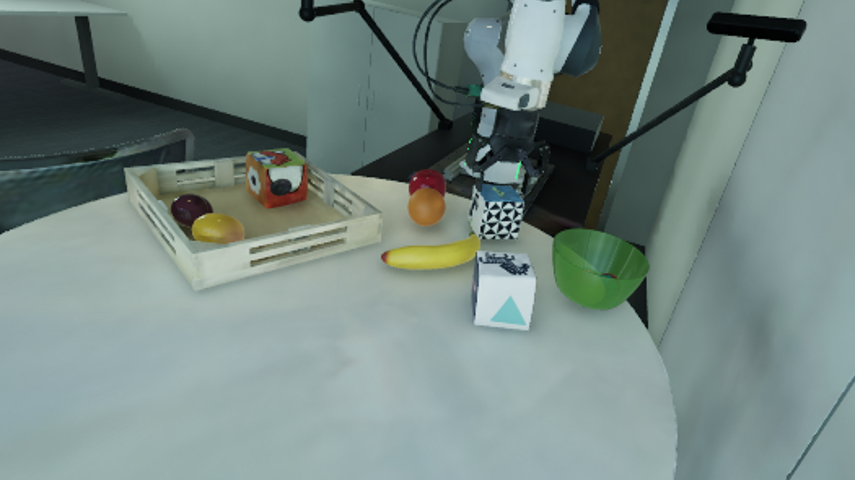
depth reading for the orange fruit at (432, 204)	86.2cm
the wooden crate at (259, 254)/the yellow banana at (458, 256) farther from lens	the yellow banana
gripper opening for the colorful plush cube at (282, 189)	10.3cm
the green bowl at (596, 256) width	13.7cm
depth to the plush cube at (500, 220)	88.2cm
width of the zebra cube at (492, 305) in scene	8.6cm
